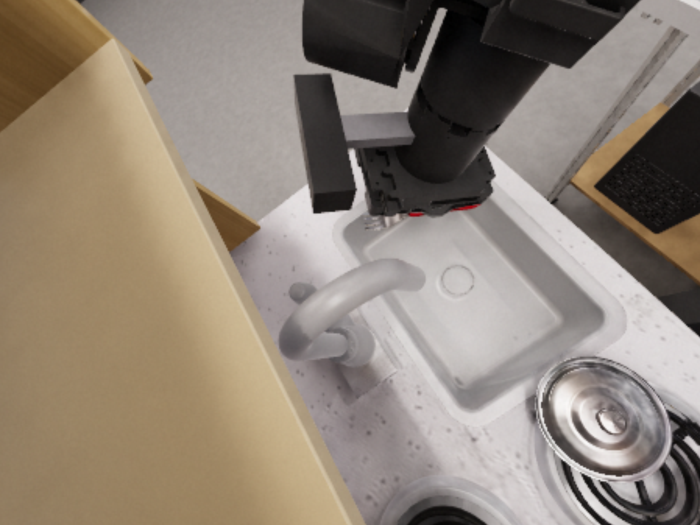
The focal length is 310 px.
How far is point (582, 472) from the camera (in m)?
0.239
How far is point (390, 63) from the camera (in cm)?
15.0
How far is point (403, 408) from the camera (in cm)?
30.5
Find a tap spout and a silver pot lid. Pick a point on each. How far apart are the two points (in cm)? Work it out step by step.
Tap spout: at (293, 334), depth ≈ 15.5 cm
Silver pot lid: at (577, 410), depth ≈ 24.5 cm
Difference in the image plane ≈ 22.6 cm
Depth difference = 24.5 − 15.5 = 9.0 cm
Distance = √(difference in the image plane² + depth difference²) = √(22.6² + 9.0²) = 24.3 cm
